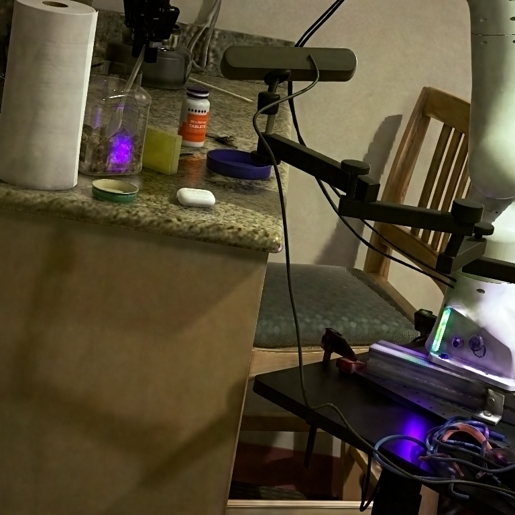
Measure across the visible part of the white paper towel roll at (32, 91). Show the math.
Physical size ≈ 12.9 cm
Edge pixels: (3, 88), (86, 98)
Size in the image = sqrt((86 - 3)^2 + (98 - 88)^2) = 84 px
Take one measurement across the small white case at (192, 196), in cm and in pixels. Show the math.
Physical size ≈ 6.2 cm
Edge pixels: (176, 195), (215, 199)
Size in the image = sqrt((215 - 176)^2 + (199 - 195)^2) = 39 px
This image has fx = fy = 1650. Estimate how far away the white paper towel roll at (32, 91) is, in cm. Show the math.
Distance from the camera = focal length * physical size / size in the image = 1650 * 12.9 / 84 = 253.4 cm
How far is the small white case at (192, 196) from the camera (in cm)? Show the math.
Distance from the camera = focal length * physical size / size in the image = 1650 * 6.2 / 39 = 262.3 cm
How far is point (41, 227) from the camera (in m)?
2.58
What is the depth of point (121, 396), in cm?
266.1
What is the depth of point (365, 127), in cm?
371.5
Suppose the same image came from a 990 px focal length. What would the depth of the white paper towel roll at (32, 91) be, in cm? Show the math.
Distance from the camera = focal length * physical size / size in the image = 990 * 12.9 / 84 = 152.0 cm
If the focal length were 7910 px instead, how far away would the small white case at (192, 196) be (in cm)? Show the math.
Distance from the camera = focal length * physical size / size in the image = 7910 * 6.2 / 39 = 1257.5 cm
